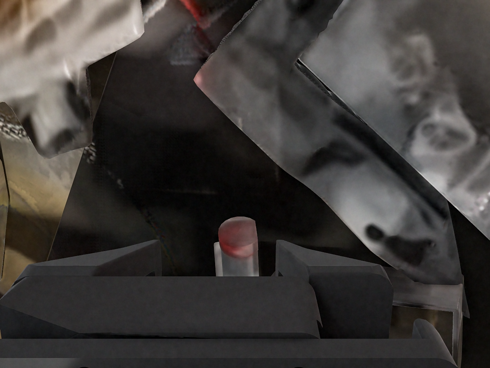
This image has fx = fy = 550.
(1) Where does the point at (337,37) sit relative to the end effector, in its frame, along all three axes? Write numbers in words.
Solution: Right: four centimetres / up: eight centimetres / forward: two centimetres
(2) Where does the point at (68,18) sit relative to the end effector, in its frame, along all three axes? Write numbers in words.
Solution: Left: six centimetres / up: eight centimetres / forward: four centimetres
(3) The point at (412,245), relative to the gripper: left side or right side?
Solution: Right
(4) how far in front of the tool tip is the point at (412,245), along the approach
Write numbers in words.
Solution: One centimetre
